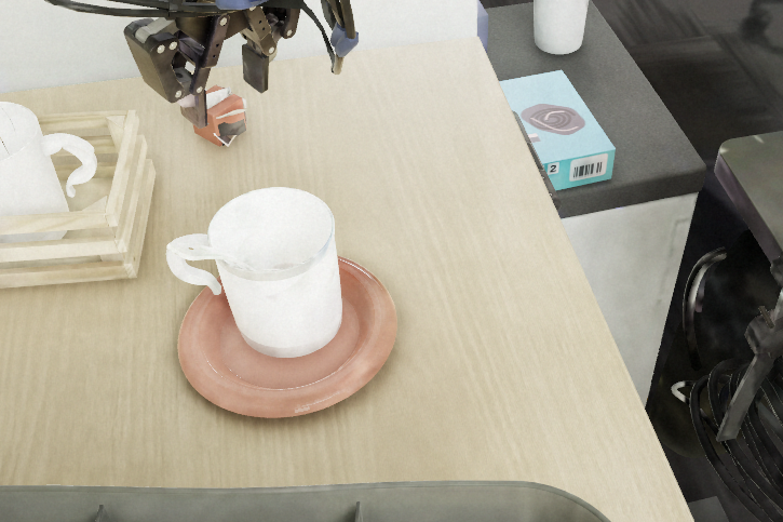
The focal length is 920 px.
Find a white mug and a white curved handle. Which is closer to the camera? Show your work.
White mug: at (268, 302), depth ≈ 53.8 cm
White curved handle: at (200, 253), depth ≈ 48.9 cm
Comparison: 48.9 < 53.8
Closer: white curved handle
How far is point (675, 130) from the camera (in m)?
1.093
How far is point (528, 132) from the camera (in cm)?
101.1
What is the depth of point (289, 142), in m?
0.734
